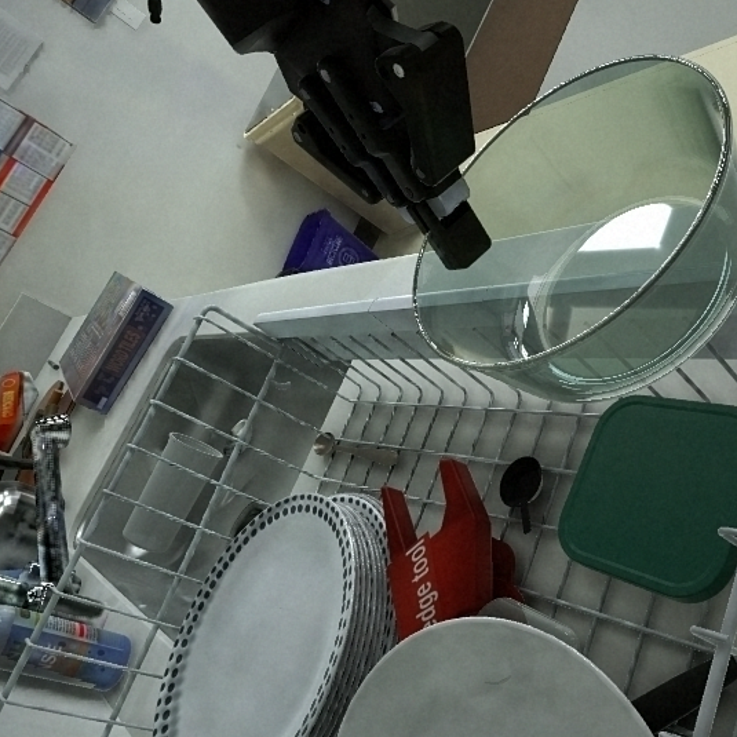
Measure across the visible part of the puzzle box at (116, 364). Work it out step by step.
Real size: about 26.7 cm
Edges: (92, 410), (155, 294)
Apparent size = sqrt((155 - 92)^2 + (410 - 294)^2) = 132 px
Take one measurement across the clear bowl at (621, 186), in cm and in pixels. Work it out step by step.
Real size: about 13.9 cm
Edges: (512, 385), (699, 66)
Apparent size = sqrt((699 - 512)^2 + (385 - 66)^2) = 370 px
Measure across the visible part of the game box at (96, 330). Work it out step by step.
Real size: about 26.5 cm
Edges: (66, 381), (128, 278)
Apparent size = sqrt((128 - 66)^2 + (381 - 278)^2) = 120 px
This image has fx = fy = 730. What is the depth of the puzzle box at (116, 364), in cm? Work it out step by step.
Depth = focal length * real size / apparent size = 730 * 26.7 / 132 = 147.7 cm
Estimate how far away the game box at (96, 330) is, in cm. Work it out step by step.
Depth = focal length * real size / apparent size = 730 * 26.5 / 120 = 161.2 cm
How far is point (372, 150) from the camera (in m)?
0.311
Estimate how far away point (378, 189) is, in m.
0.348
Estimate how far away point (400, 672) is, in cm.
44.7
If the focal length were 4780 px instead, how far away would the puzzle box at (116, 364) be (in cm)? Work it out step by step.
Depth = focal length * real size / apparent size = 4780 * 26.7 / 132 = 966.9 cm
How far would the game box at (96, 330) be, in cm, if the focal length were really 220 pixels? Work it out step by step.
Depth = focal length * real size / apparent size = 220 * 26.5 / 120 = 48.6 cm
